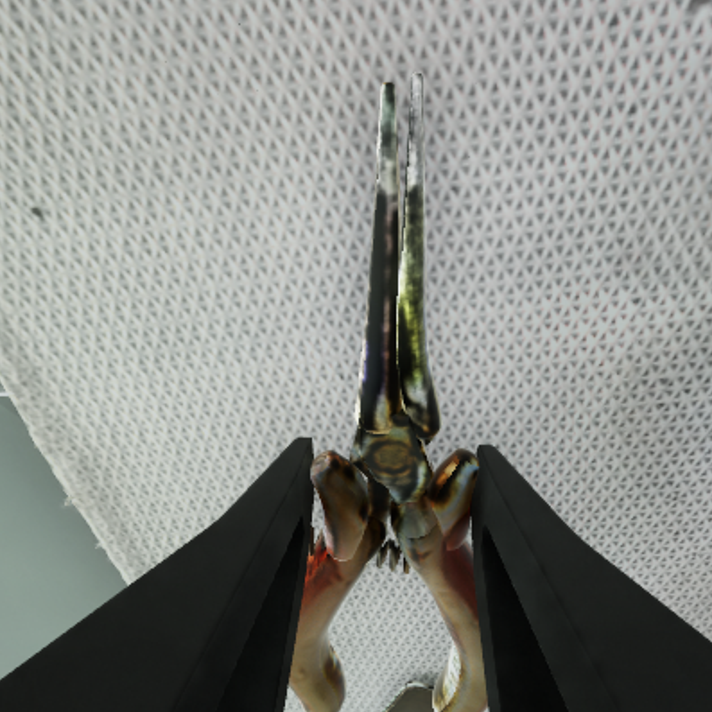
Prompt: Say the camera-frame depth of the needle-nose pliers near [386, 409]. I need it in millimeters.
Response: 93 mm

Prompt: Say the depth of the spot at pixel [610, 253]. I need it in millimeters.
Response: 110 mm

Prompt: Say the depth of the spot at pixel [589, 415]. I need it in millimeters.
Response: 130 mm

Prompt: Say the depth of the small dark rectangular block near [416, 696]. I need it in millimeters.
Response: 190 mm

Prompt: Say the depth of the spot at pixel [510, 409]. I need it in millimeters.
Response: 131 mm

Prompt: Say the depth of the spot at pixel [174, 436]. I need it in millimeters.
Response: 142 mm

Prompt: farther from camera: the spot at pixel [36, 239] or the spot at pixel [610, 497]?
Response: the spot at pixel [610, 497]

